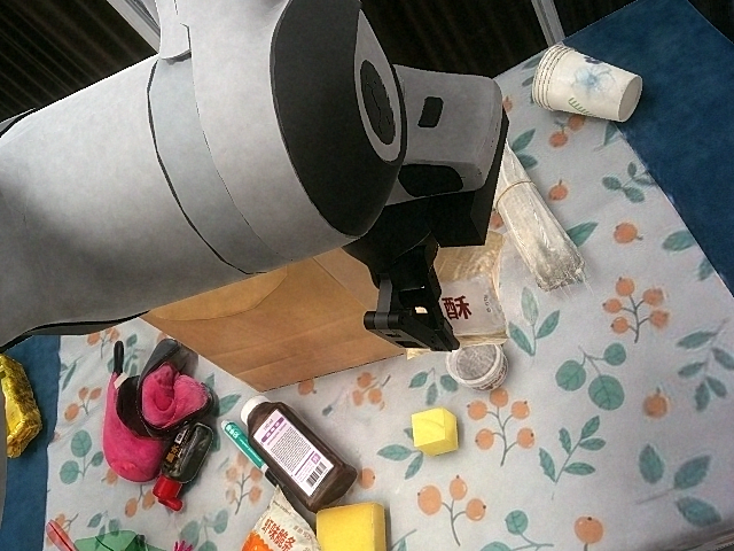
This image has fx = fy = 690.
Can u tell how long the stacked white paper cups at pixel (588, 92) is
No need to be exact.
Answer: About 5 in
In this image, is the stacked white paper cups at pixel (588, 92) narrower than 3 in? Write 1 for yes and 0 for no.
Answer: 1
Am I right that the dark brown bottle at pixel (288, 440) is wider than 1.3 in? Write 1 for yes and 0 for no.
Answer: 1
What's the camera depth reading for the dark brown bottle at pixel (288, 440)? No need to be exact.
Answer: About 30 in
